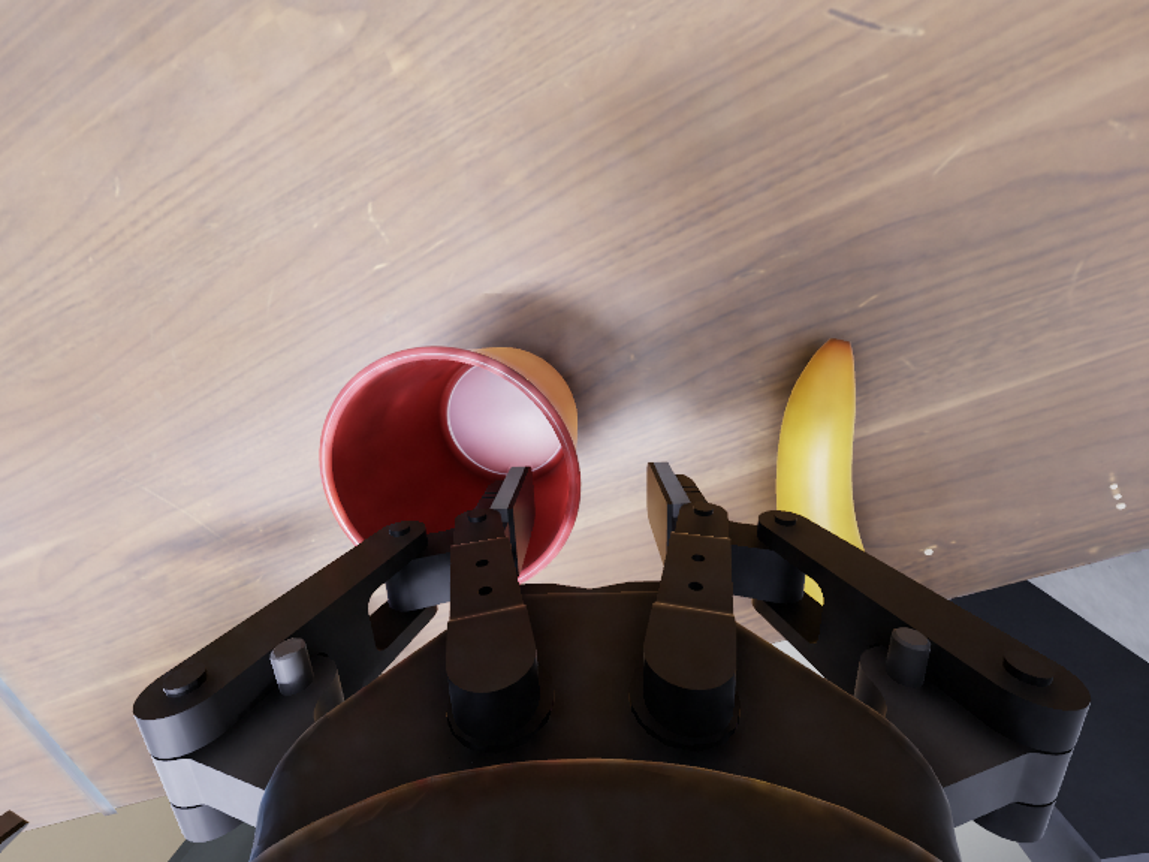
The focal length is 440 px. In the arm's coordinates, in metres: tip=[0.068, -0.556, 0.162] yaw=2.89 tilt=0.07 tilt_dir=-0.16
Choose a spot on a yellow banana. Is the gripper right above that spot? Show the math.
Yellow banana: at (820, 401)
Where the gripper would land: (599, 431)
Error right in the picture ≈ 0.097 m
Error up in the picture ≈ 0.020 m
Picture right, in the arm's axes = (cos(yaw), sin(yaw)) = (cos(2.89), sin(2.89)) = (-0.969, 0.249)
Picture up, in the arm's axes = (-sin(yaw), cos(yaw)) = (-0.249, -0.969)
Move = error right * picture right + error up * picture up = 0.097 * (-0.969, 0.249) + 0.020 * (-0.249, -0.969) = (-0.099, 0.005) m
New position = tip + move = (0.068, -0.556) + (-0.099, 0.005) = (-0.031, -0.551) m
Length of the move = sqrt((-0.099)^2 + 0.005^2) = 0.099 m
Lined up (within 0.02 m)? 0.099 >= 0.02, so no
